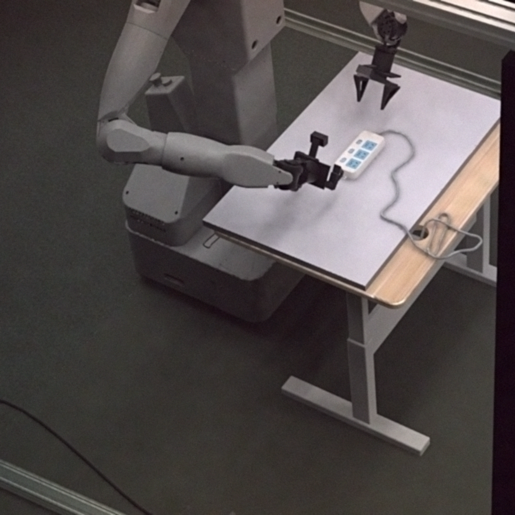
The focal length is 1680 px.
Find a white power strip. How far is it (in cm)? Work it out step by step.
Location: (357, 158)
Edges: (349, 145), (369, 163)
Span in the image = sqrt((369 - 349)^2 + (163 - 145)^2) = 27 px
Actual span ≈ 7.6 cm
Distance from the camera = focal length * actual span / span in the image = 1680 * 7.6 / 27 = 472.9 cm
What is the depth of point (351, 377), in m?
4.685
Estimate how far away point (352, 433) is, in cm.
481.7
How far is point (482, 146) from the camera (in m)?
4.676
